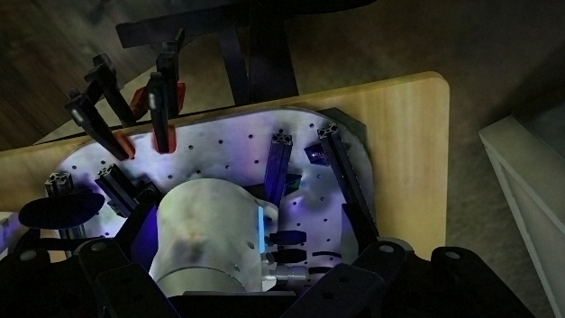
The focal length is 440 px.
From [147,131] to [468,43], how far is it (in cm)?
127.6

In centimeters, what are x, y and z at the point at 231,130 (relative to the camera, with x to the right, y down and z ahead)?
(-6.6, -3.7, 56.6)

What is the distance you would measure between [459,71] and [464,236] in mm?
792

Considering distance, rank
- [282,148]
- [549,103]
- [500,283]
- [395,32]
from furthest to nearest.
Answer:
[549,103], [395,32], [282,148], [500,283]

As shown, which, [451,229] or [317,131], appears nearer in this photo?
[317,131]

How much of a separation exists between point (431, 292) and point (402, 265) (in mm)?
13

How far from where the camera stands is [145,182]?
60.3 cm

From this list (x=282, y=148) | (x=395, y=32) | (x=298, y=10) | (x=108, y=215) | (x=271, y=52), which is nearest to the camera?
(x=282, y=148)

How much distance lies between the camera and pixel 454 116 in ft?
5.40

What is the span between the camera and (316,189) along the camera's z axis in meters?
0.62

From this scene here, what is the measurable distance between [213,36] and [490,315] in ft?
4.64

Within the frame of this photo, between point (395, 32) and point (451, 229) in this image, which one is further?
point (451, 229)

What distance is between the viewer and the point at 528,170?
1.43 metres

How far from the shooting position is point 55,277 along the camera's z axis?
0.13 meters

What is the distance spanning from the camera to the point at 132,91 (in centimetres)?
150.7

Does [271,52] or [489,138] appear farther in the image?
[489,138]

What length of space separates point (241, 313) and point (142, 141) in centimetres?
49.4

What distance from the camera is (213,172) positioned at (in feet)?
1.97

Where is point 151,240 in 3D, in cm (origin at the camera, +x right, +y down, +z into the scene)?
(-5.2, 3.2, 17.4)

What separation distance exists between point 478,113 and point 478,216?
50.4 centimetres

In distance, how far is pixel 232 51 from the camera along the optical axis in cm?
133.4

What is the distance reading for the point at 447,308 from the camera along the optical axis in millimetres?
133

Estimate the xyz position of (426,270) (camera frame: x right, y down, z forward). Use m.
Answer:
(0.043, 0.034, 0.136)
